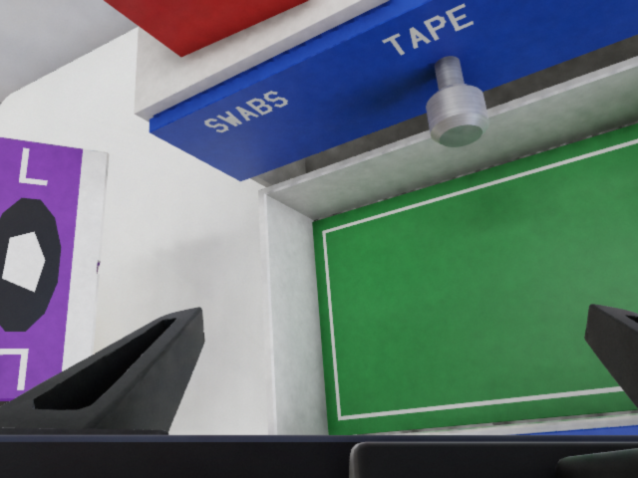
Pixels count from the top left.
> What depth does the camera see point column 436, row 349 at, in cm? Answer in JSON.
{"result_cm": 26.7}
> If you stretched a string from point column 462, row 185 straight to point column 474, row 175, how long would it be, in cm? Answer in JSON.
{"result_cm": 0.8}
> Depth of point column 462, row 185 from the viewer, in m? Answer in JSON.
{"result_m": 0.283}
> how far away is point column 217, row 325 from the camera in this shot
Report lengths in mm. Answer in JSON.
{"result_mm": 374}
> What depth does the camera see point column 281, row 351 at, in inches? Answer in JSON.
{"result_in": 10.7}
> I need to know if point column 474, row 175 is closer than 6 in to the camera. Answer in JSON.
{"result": false}
